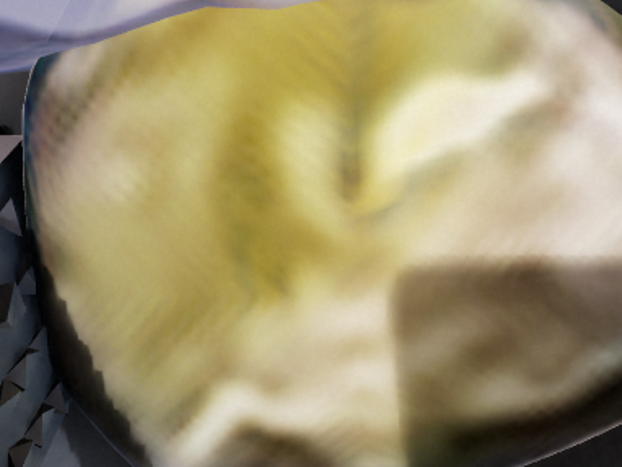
Tell me the distance between the camera and the yellowish leaf scrap at column 209, row 321. I need it in inches.
=> The depth is 2.5 inches.
how far is the spot at column 442, row 368 from the yellowish leaf scrap at column 209, row 321 in real life
I need it in inches.
=> It comes to 0.7 inches.
Say the depth of the spot at column 616, row 257. I need it in inches.
=> I'd say 2.3 inches.
distance from camera to the spot at column 442, row 368, in inches?
=> The depth is 2.5 inches.
